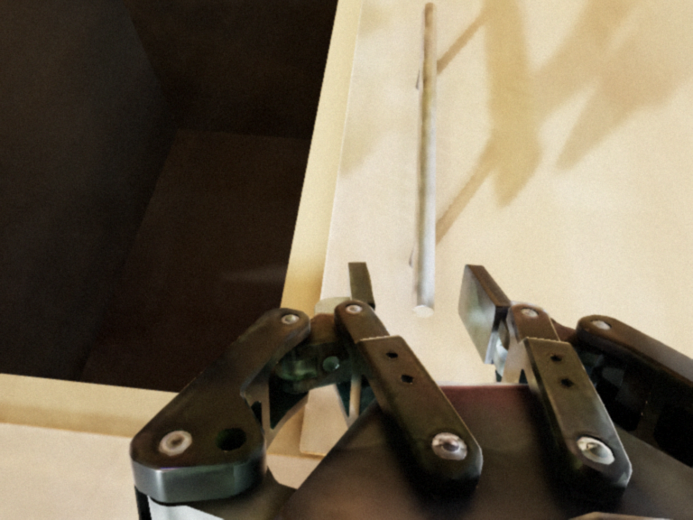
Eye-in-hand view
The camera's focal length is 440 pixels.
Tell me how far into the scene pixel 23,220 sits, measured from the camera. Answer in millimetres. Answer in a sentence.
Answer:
The z-distance from the camera to pixel 23,220 is 512 mm.
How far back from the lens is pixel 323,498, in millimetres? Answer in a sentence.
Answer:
In this image, the depth of pixel 323,498 is roughly 72 mm.
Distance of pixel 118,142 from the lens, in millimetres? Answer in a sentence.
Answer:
Seen from the camera, pixel 118,142 lies at a depth of 686 mm.
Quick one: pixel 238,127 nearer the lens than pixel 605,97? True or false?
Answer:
false
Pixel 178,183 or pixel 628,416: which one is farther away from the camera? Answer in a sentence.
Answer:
Between pixel 178,183 and pixel 628,416, the one lying at greater depth is pixel 178,183.
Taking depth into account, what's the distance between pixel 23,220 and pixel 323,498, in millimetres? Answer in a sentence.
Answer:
Pixel 23,220 and pixel 323,498 are 584 mm apart.
